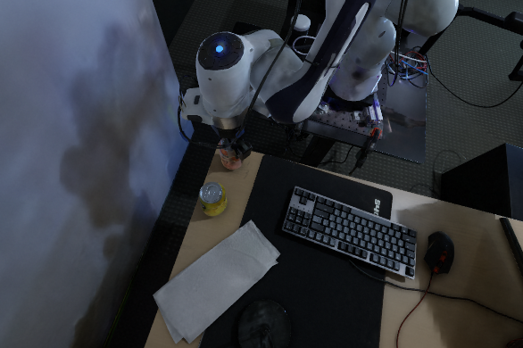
### How much is the width of the white folded paper?
A) 0.62 m
B) 0.38 m
C) 0.23 m
D) 0.14 m
D

### Distance of the yellow soda can at 213,194 relative to the white folded paper at 228,262?
A) 0.12 m
B) 0.07 m
C) 0.05 m
D) 0.18 m
D

